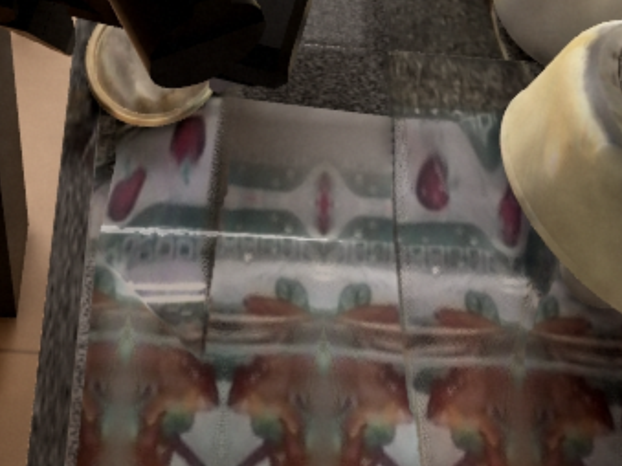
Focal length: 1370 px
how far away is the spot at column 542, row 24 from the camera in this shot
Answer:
around 90.4 centimetres
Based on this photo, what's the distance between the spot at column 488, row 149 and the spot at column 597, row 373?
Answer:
around 15.8 centimetres
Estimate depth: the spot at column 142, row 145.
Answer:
around 85.2 centimetres
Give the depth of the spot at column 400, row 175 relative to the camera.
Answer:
around 87.0 centimetres
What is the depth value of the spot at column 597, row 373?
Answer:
around 82.6 centimetres
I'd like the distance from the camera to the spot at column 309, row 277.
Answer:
around 83.3 centimetres
